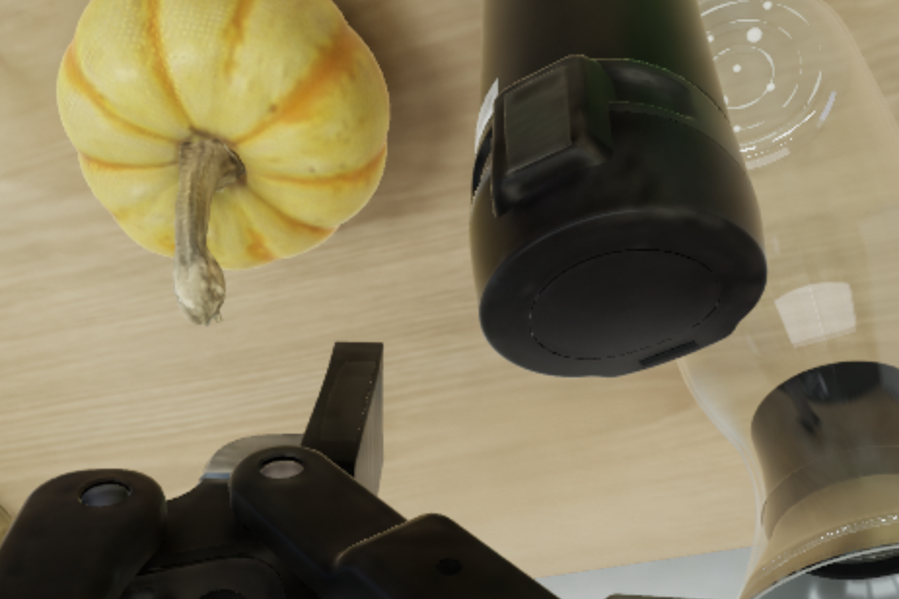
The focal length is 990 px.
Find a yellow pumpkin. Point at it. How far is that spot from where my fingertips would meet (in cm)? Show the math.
Where the fingertips would meet: pixel (645, 370), depth ≈ 16.9 cm
Yellow pumpkin: pixel (275, 117), depth ≈ 35.5 cm
Ahead = object depth − fingertip depth = 35.5 − 16.9 = 18.6 cm
Right of the fingertips ≈ -10.0 cm
Down from the fingertips ≈ -8.8 cm
Distance = √(ahead² + right² + down²) = √(18.6² + (-10.0)² + (-8.8)²) = 22.9 cm
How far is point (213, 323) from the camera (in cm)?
52.1
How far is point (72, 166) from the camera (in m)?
0.453
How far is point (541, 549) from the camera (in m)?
0.659
